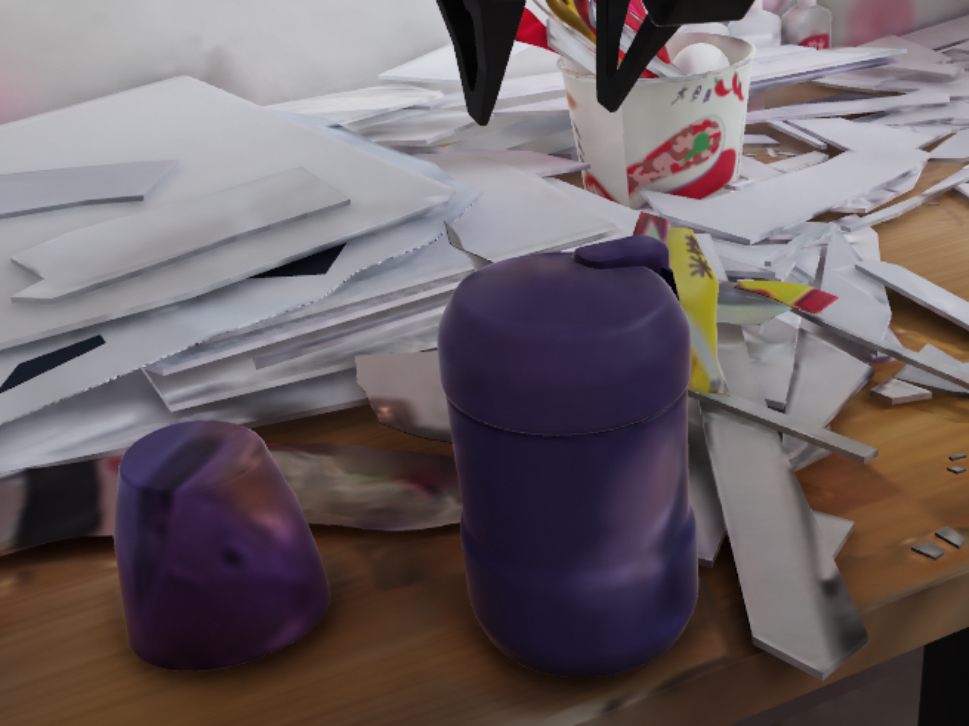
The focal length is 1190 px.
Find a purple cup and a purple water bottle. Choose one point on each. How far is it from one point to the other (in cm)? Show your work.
Purple cup: pixel (233, 546), depth ~ 36.8 cm
Purple water bottle: pixel (598, 531), depth ~ 34.4 cm
Difference in the image plane ~ 11.2 cm
Depth difference = 36.8 - 34.4 = 2.4 cm
Straight-line distance = sqrt(difference in the image plane**2 + depth difference**2) = sqrt(11.2**2 + 2.4**2) = 11.5 cm
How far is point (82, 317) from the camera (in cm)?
51.2
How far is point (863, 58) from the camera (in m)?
0.92
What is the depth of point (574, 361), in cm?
32.1
